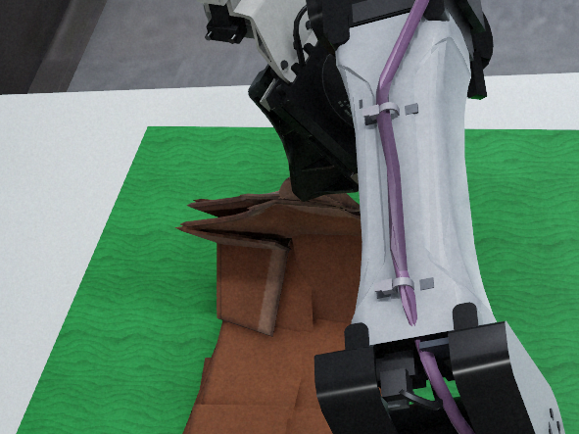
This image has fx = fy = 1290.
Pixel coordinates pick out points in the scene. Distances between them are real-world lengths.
Going straight from the point at 87,274 to the point at 390,0 covers 59.1 cm.
From the viewpoint of this photo, the point at 228,405 is 101.8 cm away.
When the point at 213,383 and the point at 390,0 are compared by camera distance, the farther is the point at 213,383.
The depth of the point at 87,274 is 118.6 cm.
The point at 358,67 has a depth from the camera of 66.2 cm.
The distance from the camera to the point at 479,180 is 107.4 cm.
The point at 176,322 sits 111.4 cm from the camera.
